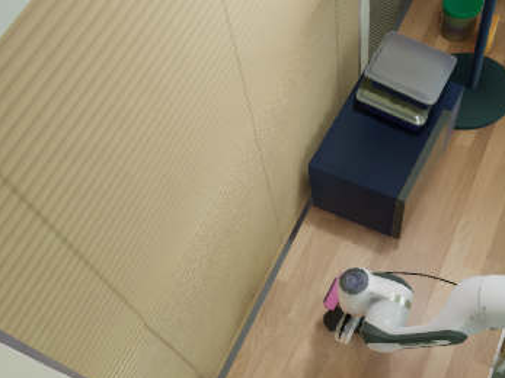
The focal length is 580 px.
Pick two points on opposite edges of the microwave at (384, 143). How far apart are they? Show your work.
Real size ~ 33.9 cm
Opposite edges: (335, 119), (434, 169)
Apparent size = sqrt((434 - 335)**2 + (169 - 119)**2) = 111 px
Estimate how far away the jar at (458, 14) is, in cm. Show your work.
Real size ~ 11.7 cm
Opposite edges: (442, 13), (478, 17)
Apparent size = sqrt((478 - 442)**2 + (17 - 13)**2) = 36 px
Depth = focal length * real size / apparent size = 580 * 11.7 / 36 = 188.5 cm
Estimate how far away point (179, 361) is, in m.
1.368
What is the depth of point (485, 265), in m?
1.657
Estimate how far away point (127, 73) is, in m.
0.812
